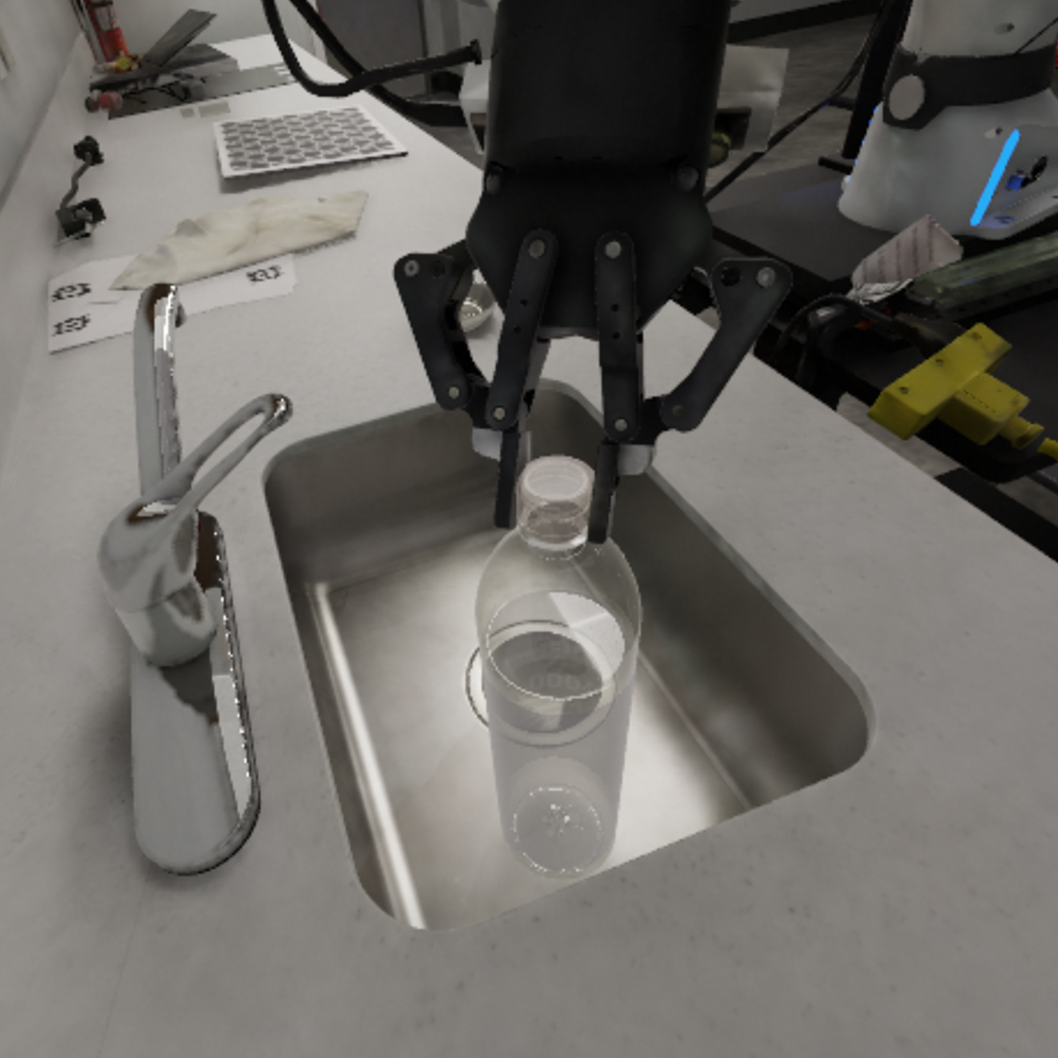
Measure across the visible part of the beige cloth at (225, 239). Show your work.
Actual span ≈ 33.4 cm
Edges: (126, 268), (366, 200)
Span in the image = √((366 - 126)² + (268 - 200)²) = 249 px
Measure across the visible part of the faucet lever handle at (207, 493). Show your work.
Actual span ≈ 13.3 cm
Edges: (106, 595), (292, 409)
Span in the image = √((292 - 106)² + (595 - 409)²) = 263 px
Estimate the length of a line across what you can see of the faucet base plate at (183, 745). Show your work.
Actual span ≈ 6.1 cm
Edges: (131, 696), (246, 691)
Span in the image = √((246 - 131)² + (696 - 691)²) = 115 px
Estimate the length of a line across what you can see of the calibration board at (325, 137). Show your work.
Actual span ≈ 29.6 cm
Edges: (219, 152), (386, 129)
Span in the image = √((386 - 219)² + (152 - 129)²) = 169 px
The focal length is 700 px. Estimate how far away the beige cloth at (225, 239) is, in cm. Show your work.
Depth = focal length · actual span / span in the image = 700 · 33.4 / 249 = 93.9 cm
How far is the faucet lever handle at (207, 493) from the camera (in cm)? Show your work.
Depth = focal length · actual span / span in the image = 700 · 13.3 / 263 = 35.4 cm
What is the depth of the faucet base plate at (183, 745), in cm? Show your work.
Depth = focal length · actual span / span in the image = 700 · 6.1 / 115 = 37.1 cm
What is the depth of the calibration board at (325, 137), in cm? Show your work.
Depth = focal length · actual span / span in the image = 700 · 29.6 / 169 = 122.6 cm
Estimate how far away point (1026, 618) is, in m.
0.367
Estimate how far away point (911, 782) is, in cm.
31.2
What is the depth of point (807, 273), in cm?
62.6
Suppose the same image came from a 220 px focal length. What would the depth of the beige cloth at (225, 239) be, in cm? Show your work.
Depth = focal length · actual span / span in the image = 220 · 33.4 / 249 = 29.5 cm
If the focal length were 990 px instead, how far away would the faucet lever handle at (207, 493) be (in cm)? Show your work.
Depth = focal length · actual span / span in the image = 990 · 13.3 / 263 = 50.1 cm
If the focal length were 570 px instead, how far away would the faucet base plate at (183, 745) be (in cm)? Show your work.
Depth = focal length · actual span / span in the image = 570 · 6.1 / 115 = 30.2 cm
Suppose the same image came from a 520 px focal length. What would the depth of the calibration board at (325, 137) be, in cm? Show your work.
Depth = focal length · actual span / span in the image = 520 · 29.6 / 169 = 91.1 cm
